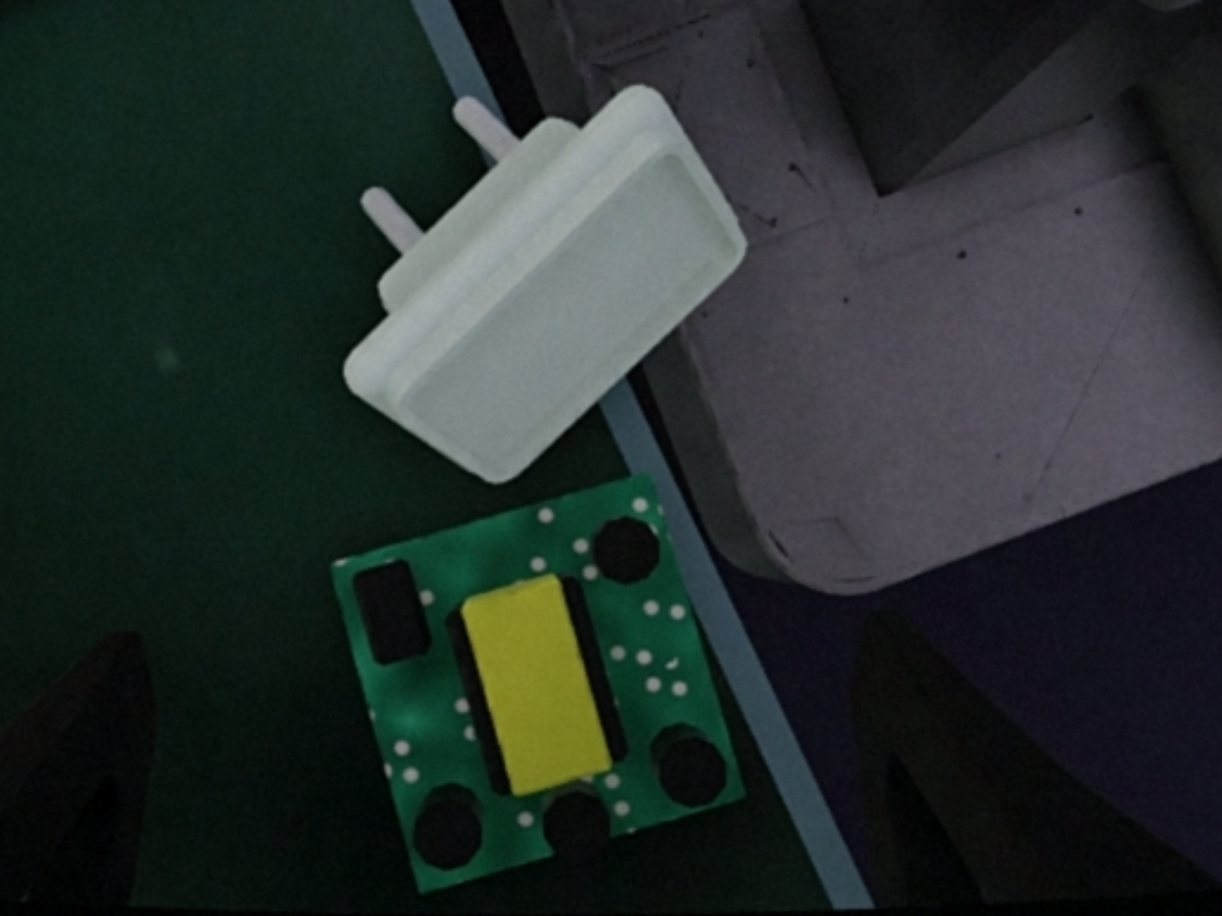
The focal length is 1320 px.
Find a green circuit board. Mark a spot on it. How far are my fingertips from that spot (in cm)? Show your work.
Where the fingertips would meet: at (501, 658), depth ≈ 14.4 cm
Green circuit board: at (592, 736), depth ≈ 16.5 cm
Forward = object depth - fingertip depth = 16.5 - 14.4 = 2.1 cm
Right of the fingertips ≈ 1.1 cm
Down from the fingertips ≈ 1.4 cm
Straight-line distance = sqrt(forward^2 + right^2 + down^2) = sqrt(2.1^2 + 1.1^2 + 1.4^2) = 2.8 cm
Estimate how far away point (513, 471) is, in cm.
17.5
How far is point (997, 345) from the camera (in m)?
0.682
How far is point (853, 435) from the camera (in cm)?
67.8
